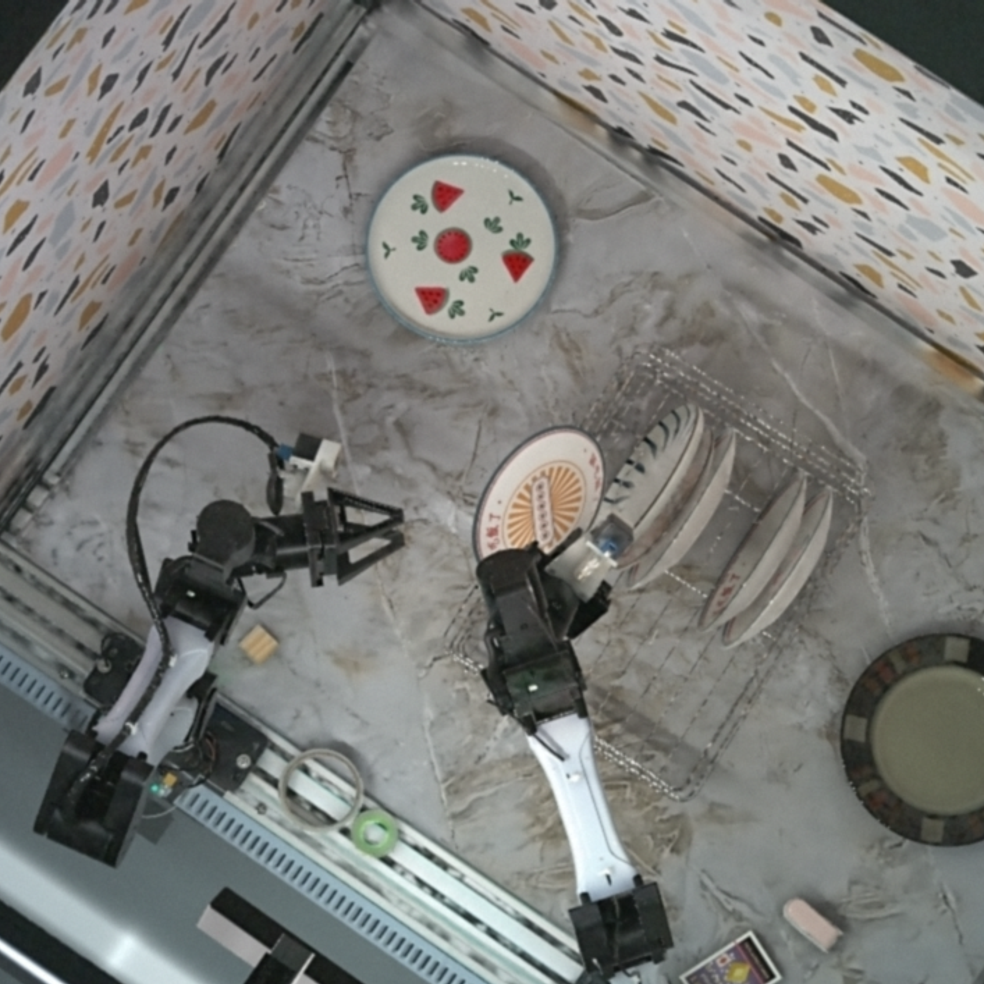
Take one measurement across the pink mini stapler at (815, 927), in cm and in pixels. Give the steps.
Real size ≈ 6.7 cm
Edges: (785, 903), (835, 943)
Size in pixels = √((835 - 785)² + (943 - 903)²) = 64 px
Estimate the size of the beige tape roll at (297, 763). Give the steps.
Real size ≈ 9.0 cm
Edges: (320, 748), (320, 834)
Size in pixels = 834 - 748 = 86 px
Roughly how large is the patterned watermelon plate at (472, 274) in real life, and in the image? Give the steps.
Real size ≈ 20.8 cm
Edges: (364, 248), (558, 248)
Size in pixels = 558 - 364 = 194 px
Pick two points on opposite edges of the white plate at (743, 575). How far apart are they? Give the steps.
Real size ≈ 18.2 cm
Edges: (708, 631), (805, 485)
Size in pixels = √((805 - 708)² + (631 - 485)²) = 175 px
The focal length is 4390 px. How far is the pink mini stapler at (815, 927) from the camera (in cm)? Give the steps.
Distance from the camera = focal length × real size / size in pixels = 4390 × 6.7 / 64 = 459.6 cm
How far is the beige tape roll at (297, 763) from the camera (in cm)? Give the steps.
Distance from the camera = focal length × real size / size in pixels = 4390 × 9.0 / 86 = 459.4 cm
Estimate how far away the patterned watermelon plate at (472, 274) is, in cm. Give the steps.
Distance from the camera = focal length × real size / size in pixels = 4390 × 20.8 / 194 = 470.7 cm
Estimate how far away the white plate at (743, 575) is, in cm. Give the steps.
Distance from the camera = focal length × real size / size in pixels = 4390 × 18.2 / 175 = 456.6 cm
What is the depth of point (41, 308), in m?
4.48
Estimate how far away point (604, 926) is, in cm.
420.9
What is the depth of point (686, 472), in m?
4.63
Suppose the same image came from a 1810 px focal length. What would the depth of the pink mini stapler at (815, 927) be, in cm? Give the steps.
Distance from the camera = focal length × real size / size in pixels = 1810 × 6.7 / 64 = 189.5 cm
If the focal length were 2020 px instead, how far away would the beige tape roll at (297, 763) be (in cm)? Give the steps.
Distance from the camera = focal length × real size / size in pixels = 2020 × 9.0 / 86 = 211.4 cm
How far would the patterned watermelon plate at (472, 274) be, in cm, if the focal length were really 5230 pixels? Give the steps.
Distance from the camera = focal length × real size / size in pixels = 5230 × 20.8 / 194 = 560.7 cm
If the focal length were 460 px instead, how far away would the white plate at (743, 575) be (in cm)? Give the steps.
Distance from the camera = focal length × real size / size in pixels = 460 × 18.2 / 175 = 47.8 cm
